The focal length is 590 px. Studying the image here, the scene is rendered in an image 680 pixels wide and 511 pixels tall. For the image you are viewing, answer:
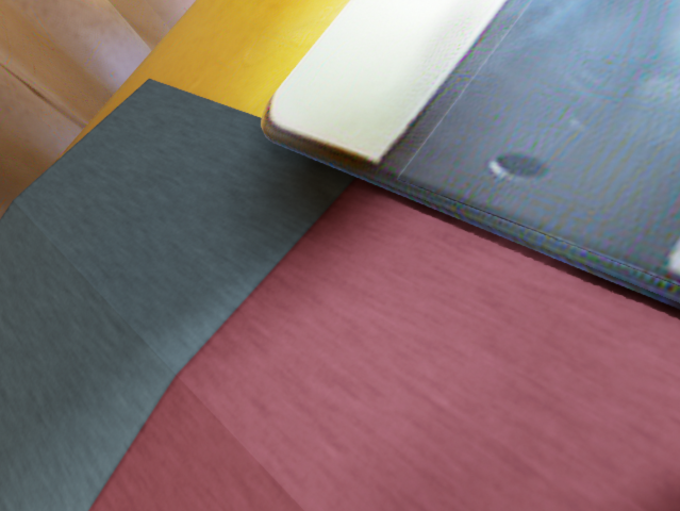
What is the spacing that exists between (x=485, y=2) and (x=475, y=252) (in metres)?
0.072

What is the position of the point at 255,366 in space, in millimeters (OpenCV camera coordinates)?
(-17, 23, 119)

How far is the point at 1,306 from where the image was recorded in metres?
0.188

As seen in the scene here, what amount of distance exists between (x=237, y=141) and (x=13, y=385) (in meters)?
0.094

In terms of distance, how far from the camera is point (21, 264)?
0.192 metres

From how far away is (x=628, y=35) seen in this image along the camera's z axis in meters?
0.118

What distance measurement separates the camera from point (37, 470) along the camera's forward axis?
0.464 feet

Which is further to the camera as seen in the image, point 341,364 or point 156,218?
point 156,218

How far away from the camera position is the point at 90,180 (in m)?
0.201

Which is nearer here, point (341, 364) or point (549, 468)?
point (549, 468)

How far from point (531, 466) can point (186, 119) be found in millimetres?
158

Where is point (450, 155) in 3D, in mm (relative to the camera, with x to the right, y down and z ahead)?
(24, -21, 126)

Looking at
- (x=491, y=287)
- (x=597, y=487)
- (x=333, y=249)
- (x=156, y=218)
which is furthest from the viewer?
(x=156, y=218)

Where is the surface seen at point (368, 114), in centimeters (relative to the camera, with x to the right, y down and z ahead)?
(0.7, -3.6, 14.7)

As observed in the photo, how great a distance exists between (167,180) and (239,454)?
99mm

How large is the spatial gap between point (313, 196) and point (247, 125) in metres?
0.048

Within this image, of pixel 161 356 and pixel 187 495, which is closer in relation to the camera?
pixel 187 495

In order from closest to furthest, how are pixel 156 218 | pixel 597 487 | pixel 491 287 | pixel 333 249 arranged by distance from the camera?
pixel 597 487 → pixel 491 287 → pixel 333 249 → pixel 156 218

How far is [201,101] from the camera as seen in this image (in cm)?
20.2

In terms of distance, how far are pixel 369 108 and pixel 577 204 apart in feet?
0.206

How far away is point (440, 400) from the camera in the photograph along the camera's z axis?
98mm

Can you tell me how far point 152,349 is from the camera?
0.136 metres

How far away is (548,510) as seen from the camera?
0.267 ft
